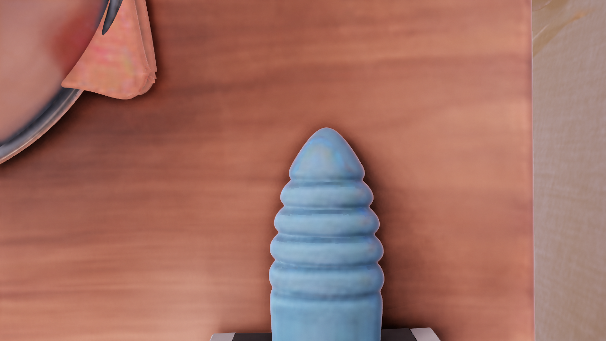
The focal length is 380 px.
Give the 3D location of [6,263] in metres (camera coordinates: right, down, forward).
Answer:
(-0.068, 0.021, 0.086)

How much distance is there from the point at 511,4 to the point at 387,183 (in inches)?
1.89

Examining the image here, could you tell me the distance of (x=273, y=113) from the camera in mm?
85

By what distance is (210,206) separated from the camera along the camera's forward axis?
0.281 ft

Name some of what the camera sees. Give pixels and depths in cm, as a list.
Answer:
- orange towel (111, 56): 7.7 cm
- blue handled fork (306, 303): 7.0 cm

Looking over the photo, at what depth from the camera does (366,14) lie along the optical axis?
84 mm

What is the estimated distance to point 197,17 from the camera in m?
0.084

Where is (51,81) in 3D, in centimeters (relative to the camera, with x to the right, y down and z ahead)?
(-5.0, -1.8, 7.5)

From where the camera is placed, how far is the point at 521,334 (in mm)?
88

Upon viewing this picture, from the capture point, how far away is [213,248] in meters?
0.086

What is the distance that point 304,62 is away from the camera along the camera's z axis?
0.276 ft

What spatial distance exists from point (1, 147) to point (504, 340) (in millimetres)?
119

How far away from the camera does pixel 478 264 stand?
87 mm
